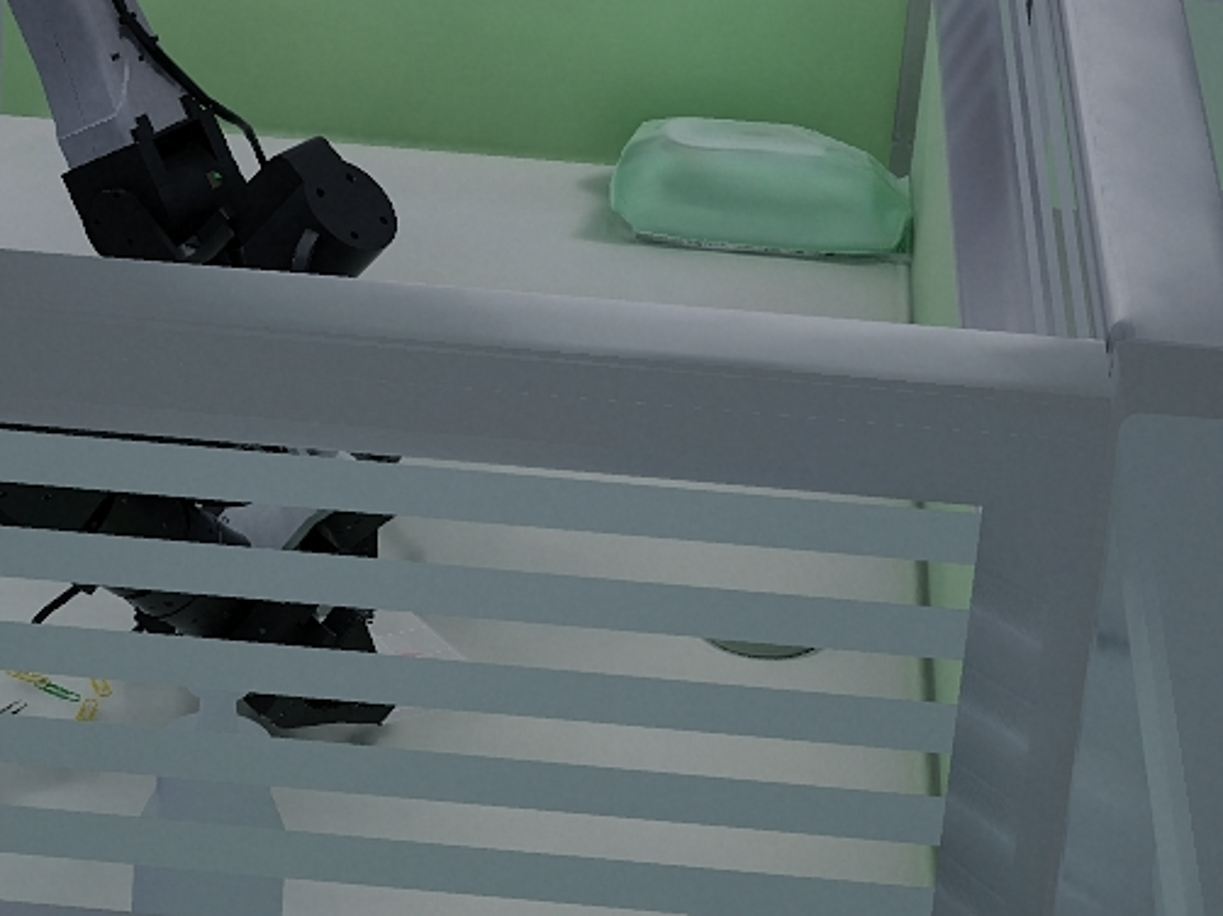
length estimate for the green wet wipes pack at (785, 181) (m) = 0.18
camera-to-green wet wipes pack at (785, 181) distance (m) = 3.02
width of the green wet wipes pack at (785, 181) (m) = 0.08
